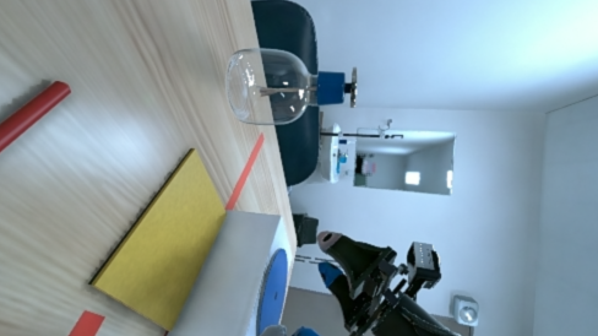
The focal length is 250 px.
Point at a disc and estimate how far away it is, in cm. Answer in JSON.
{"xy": [267, 301], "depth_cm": 27.6}
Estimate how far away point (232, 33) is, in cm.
31.9
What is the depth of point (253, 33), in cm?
38.0
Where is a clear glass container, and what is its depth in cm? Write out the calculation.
Location: (254, 93)
Edge pixels: (225, 86), (317, 86)
Size in pixels = 317 - 225 = 92 px
Physical size: about 10.9 cm
Depth = focal length * physical size / size in pixels = 250 * 10.9 / 92 = 29.6 cm
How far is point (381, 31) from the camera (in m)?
1.297
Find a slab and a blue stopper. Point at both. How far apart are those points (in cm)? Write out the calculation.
Slab: at (140, 260), depth: about 19.6 cm
Blue stopper: at (331, 87), depth: about 29.5 cm
Gap across the image: about 23.4 cm
Depth gap = 29.5 - 19.6 = 9.9 cm
Distance = sqrt(gap across the image^2 + depth gap^2) = sqrt(23.4^2 + 9.9^2) = 25.4 cm
